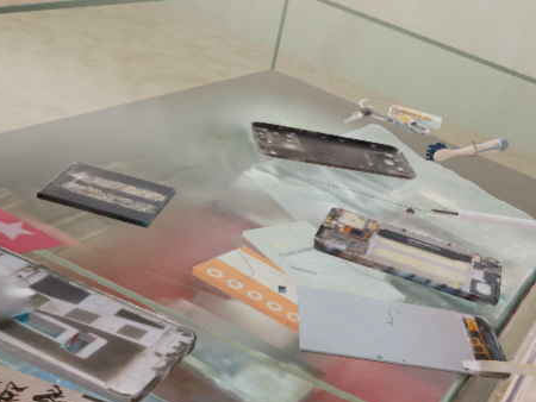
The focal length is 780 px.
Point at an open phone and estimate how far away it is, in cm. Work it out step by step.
Pixel: (367, 242)
Opposite edges: (320, 226), (500, 285)
Size in the image = sqrt((500 - 320)^2 + (285 - 226)^2) = 189 px
Actual size ≈ 13.9 cm
Depth = focal length * actual size / size in the image = 780 * 13.9 / 189 = 57.4 cm
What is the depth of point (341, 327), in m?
0.473
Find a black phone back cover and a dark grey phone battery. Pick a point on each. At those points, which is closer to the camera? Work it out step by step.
Black phone back cover: at (272, 142), depth ≈ 70.5 cm
Dark grey phone battery: at (114, 198), depth ≈ 53.3 cm
Compare the depths: 53.3 < 70.5
Answer: dark grey phone battery
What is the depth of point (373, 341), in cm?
46.9
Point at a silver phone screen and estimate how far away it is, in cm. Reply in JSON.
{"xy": [469, 339], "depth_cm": 50.2}
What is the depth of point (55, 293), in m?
0.423
